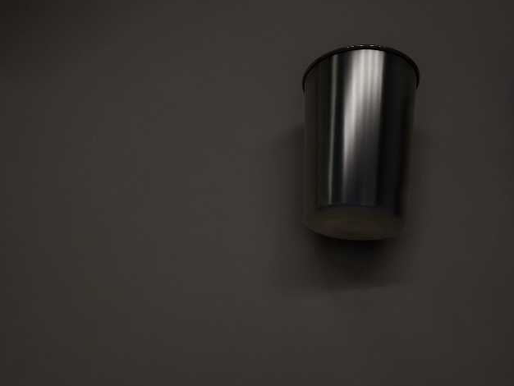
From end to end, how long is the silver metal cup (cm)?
9 cm
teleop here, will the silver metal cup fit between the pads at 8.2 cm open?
yes
